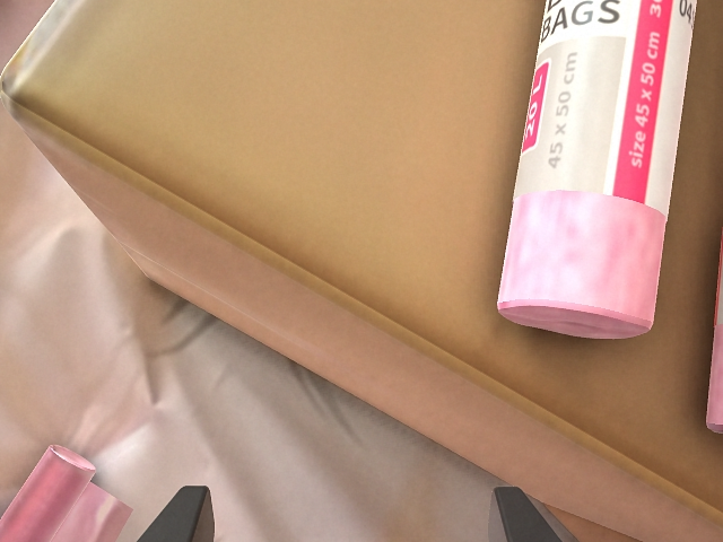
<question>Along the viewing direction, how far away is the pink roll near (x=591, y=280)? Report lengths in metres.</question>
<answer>0.130 metres from the camera.</answer>
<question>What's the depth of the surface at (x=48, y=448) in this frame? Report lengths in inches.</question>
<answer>Depth: 14.4 inches.</answer>
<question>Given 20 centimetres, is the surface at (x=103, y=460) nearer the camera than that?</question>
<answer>no</answer>
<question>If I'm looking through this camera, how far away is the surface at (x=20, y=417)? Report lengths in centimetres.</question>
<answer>I'd say 38.1 centimetres.</answer>
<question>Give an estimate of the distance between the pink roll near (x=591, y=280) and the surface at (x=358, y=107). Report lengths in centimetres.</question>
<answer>It comes to 5.7 centimetres.</answer>
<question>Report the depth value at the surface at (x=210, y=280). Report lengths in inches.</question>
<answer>Looks like 9.6 inches.</answer>
